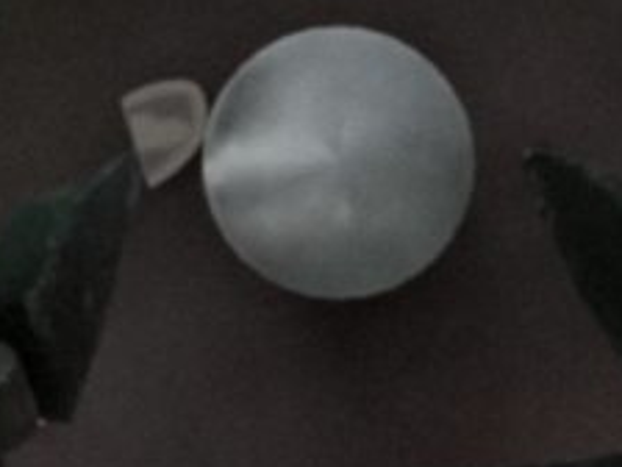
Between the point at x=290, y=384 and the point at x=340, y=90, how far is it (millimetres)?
approximately 90 millimetres
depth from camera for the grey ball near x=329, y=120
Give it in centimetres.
approximately 11.0 centimetres
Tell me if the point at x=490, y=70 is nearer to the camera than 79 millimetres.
no
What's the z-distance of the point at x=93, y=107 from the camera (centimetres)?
approximately 16.6 centimetres
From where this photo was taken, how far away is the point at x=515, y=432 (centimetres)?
approximately 17.1 centimetres
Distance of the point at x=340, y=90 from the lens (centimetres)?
approximately 11.1 centimetres
